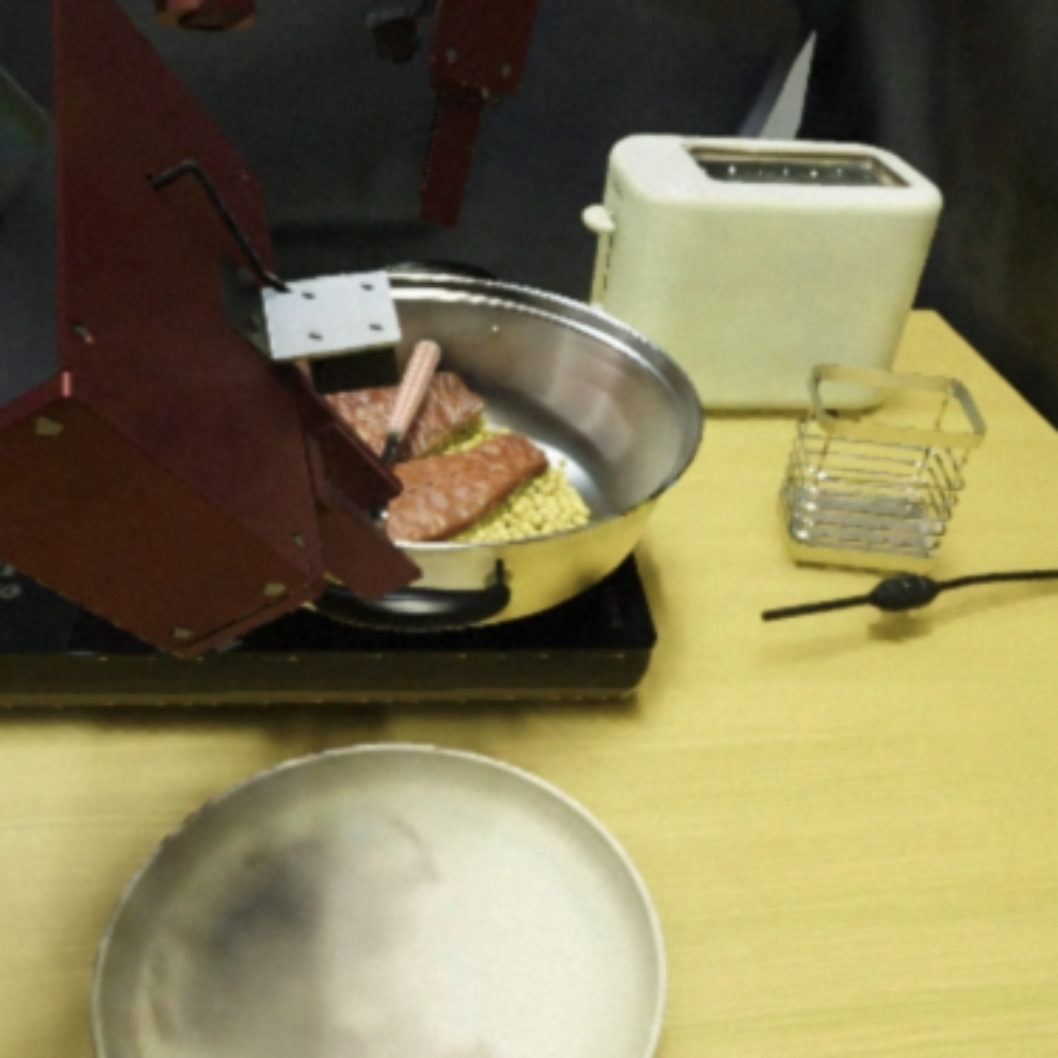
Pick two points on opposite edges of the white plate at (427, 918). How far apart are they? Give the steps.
Actual size ≈ 21.0 cm
Opposite edges: (90, 997), (665, 997)
Apparent size = 665 − 90 = 575 px
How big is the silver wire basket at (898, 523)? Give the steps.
Actual size ≈ 12.3 cm
Opposite edges: (856, 566), (904, 372)
Apparent size = √((904 − 856)² + (566 − 372)²) = 200 px
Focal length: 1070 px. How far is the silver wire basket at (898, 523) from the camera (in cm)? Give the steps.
Distance from the camera = focal length × actual size ÷ apparent size = 1070 × 12.3 ÷ 200 = 65.8 cm
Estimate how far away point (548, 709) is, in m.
0.554
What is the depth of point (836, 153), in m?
0.802
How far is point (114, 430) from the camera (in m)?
0.199
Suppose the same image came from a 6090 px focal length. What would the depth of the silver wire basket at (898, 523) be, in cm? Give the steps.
Distance from the camera = focal length × actual size ÷ apparent size = 6090 × 12.3 ÷ 200 = 374.5 cm
